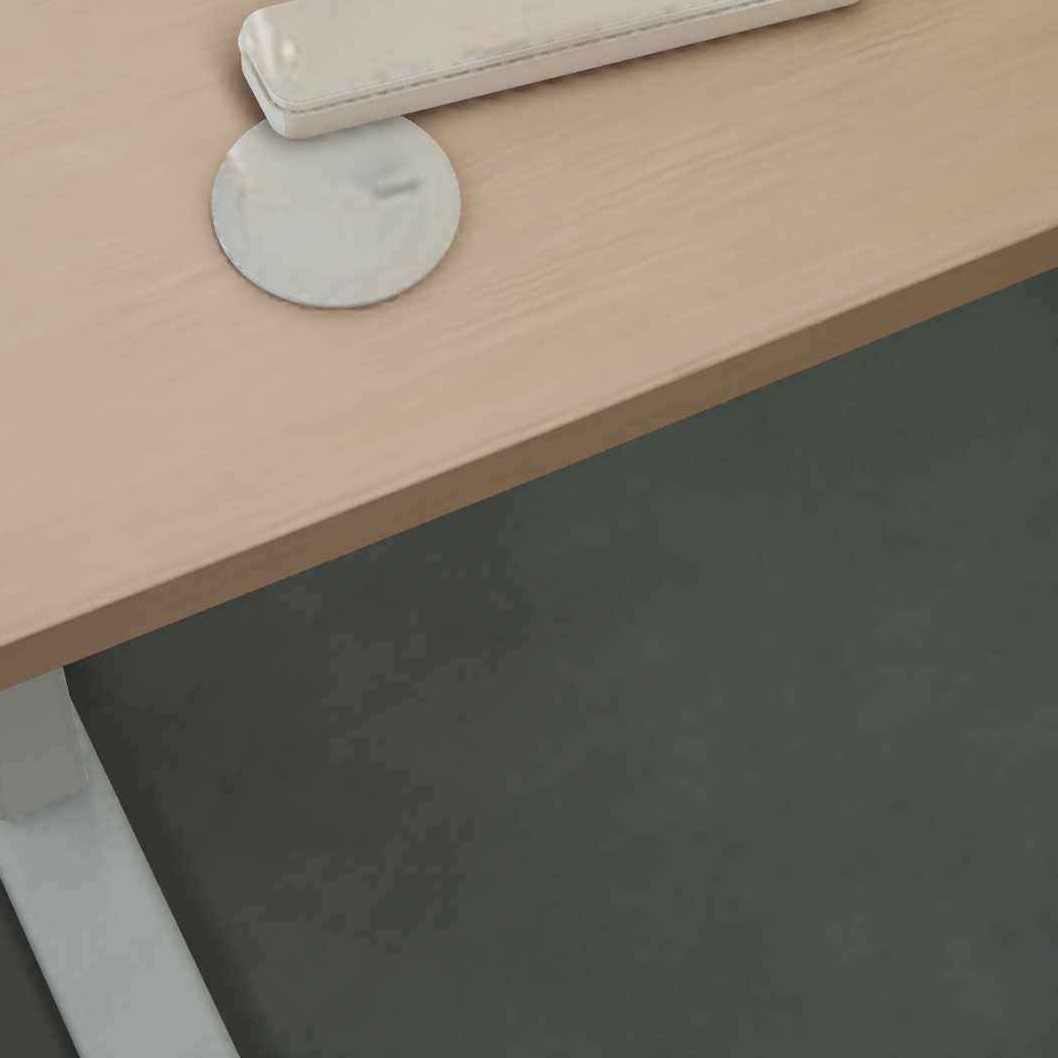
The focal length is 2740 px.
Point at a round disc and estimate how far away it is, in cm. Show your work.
Position in the image: (291, 240)
Edge pixels: (212, 215), (459, 209)
Apparent span = √((459 − 212)² + (215 − 209)²) = 247 px
True span ≈ 6.6 cm
Depth = focal length × true span ÷ apparent span = 2740 × 6.6 ÷ 247 = 73.2 cm
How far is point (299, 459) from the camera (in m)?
0.70
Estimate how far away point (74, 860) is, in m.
1.39
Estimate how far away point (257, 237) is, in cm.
72.7
